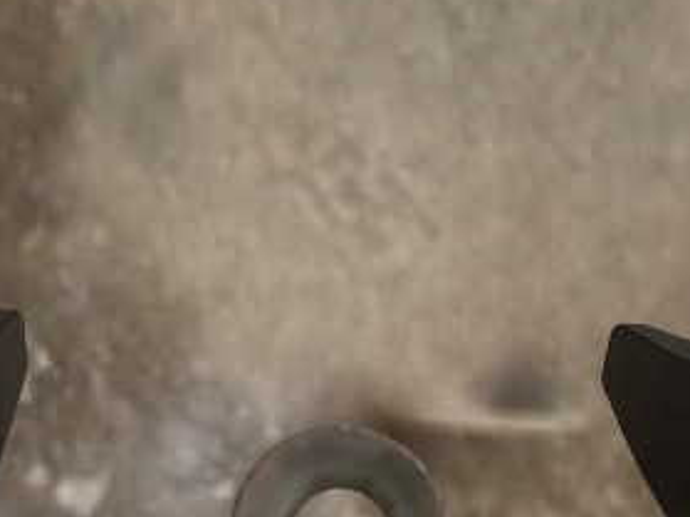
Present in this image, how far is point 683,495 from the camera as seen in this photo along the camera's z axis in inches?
3.93

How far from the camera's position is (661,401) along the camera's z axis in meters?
0.103

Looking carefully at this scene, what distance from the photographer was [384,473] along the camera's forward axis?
7.63 inches

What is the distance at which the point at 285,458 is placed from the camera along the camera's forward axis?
0.190 metres

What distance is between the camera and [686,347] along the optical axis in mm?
104

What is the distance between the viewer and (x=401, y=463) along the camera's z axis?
195 mm
